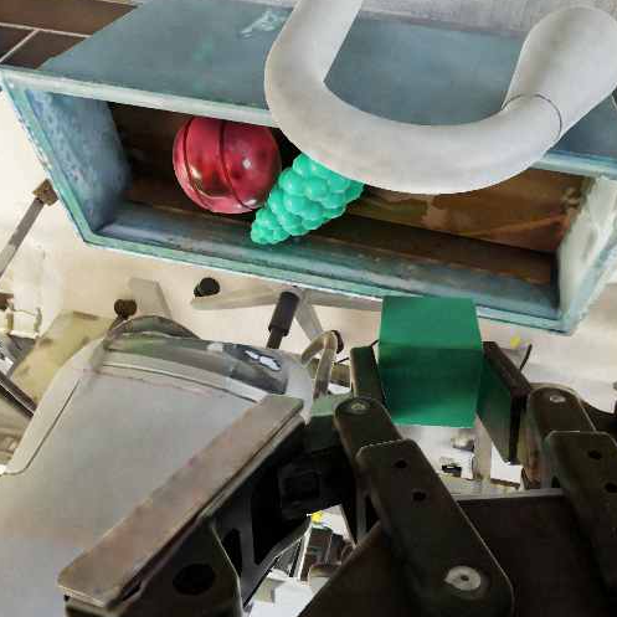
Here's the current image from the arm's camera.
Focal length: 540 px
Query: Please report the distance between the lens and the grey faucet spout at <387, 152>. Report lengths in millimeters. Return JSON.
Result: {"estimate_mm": 148}
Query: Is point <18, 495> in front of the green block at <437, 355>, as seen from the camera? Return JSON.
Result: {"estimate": false}
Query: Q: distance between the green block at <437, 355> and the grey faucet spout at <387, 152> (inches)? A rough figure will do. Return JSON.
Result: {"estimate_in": 2}
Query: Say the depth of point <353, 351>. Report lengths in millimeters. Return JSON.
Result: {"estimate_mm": 162}
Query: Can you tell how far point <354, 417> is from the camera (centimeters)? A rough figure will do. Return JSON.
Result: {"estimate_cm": 12}
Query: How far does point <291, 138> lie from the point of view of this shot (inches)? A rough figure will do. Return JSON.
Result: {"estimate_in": 7}
